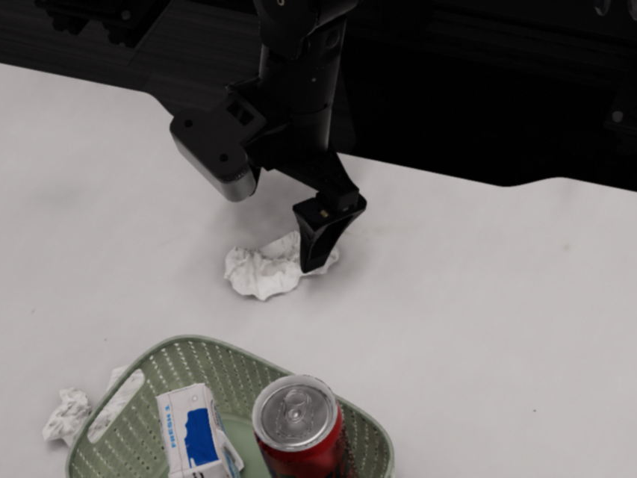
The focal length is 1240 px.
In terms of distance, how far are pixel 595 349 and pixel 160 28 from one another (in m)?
1.606

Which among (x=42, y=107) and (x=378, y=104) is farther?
(x=378, y=104)

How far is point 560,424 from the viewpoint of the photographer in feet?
3.006

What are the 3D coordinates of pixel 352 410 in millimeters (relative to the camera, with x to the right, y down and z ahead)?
(23, 117, 845)

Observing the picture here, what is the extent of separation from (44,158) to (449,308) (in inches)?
16.59

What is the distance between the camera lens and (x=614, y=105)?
1.065 m

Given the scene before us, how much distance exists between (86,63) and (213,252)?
4.545 feet

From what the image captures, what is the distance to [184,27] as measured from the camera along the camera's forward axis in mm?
2384

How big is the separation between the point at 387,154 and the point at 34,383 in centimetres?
79.2

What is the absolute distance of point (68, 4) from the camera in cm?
126.3

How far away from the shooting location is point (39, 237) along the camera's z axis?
1.107 m

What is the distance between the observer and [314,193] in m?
1.091

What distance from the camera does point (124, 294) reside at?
1.053m

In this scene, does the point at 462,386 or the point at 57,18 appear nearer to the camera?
the point at 462,386

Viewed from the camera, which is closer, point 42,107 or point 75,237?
point 75,237

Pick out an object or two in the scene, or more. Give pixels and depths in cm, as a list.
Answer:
- red drink can (319, 441): 76.7 cm

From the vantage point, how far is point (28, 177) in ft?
3.788

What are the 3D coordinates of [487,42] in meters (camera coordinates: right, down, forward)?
(0.163, -0.189, 1.198)
